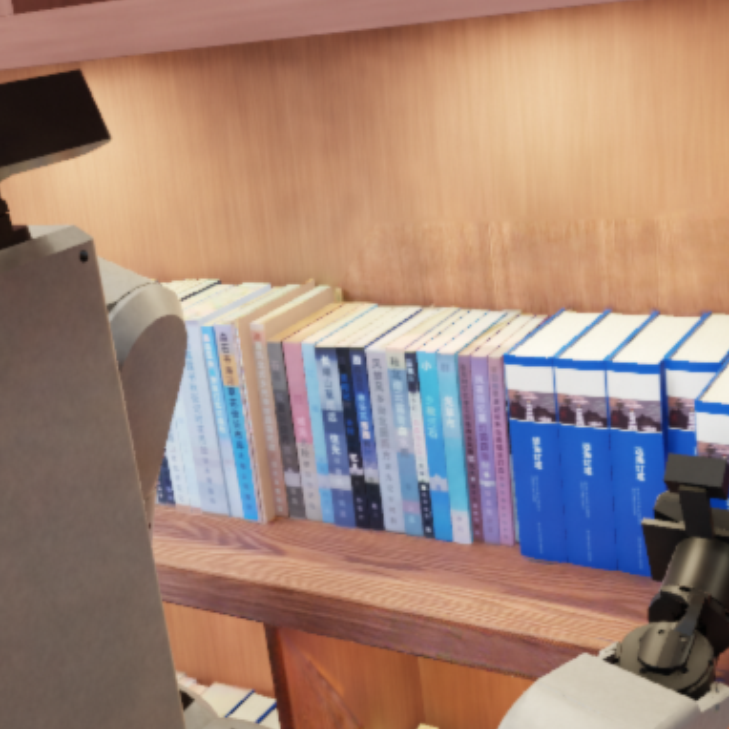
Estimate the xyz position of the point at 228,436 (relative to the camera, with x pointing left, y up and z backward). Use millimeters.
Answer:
(153, -80, -1281)

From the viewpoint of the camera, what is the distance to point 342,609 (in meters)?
1.126

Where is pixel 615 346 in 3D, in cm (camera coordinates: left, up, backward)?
(-23.5, 1.7, -108.7)

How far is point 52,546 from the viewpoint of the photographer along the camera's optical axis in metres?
0.683

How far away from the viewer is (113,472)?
727 millimetres

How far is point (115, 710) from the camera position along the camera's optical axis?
0.742m

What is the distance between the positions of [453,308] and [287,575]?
1.123 ft

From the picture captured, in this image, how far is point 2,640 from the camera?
0.653 meters

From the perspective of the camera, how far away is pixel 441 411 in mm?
1155

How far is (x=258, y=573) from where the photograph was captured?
1184 mm

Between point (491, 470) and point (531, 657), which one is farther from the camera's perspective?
point (491, 470)

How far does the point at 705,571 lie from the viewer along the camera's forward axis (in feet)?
2.843

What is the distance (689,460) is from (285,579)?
1.538ft

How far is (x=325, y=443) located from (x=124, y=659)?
51.4 centimetres

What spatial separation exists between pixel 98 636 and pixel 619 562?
0.560 m

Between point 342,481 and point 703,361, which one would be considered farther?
point 342,481

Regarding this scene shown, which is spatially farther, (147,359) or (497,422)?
(497,422)

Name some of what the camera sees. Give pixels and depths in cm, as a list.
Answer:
- paperback [294, 510]: 129.2 cm
